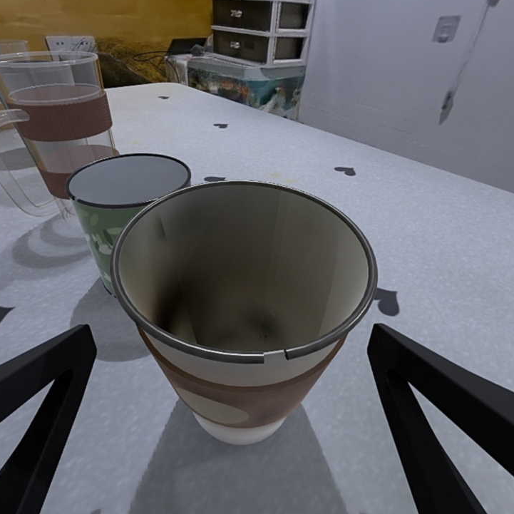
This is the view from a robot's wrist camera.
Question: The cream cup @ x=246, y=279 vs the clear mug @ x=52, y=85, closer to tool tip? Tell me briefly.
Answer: closer: the cream cup

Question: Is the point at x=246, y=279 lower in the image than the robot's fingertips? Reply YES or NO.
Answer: NO.

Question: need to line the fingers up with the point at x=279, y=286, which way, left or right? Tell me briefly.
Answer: Looks like right.

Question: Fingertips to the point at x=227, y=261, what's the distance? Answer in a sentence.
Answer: The gap is 50 millimetres.

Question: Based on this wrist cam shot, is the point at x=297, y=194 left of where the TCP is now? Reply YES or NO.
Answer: NO

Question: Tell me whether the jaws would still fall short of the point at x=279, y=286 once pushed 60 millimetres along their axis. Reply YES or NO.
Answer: NO

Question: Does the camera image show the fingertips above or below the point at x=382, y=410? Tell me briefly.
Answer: In the camera image, the fingertips are above the point at x=382, y=410.

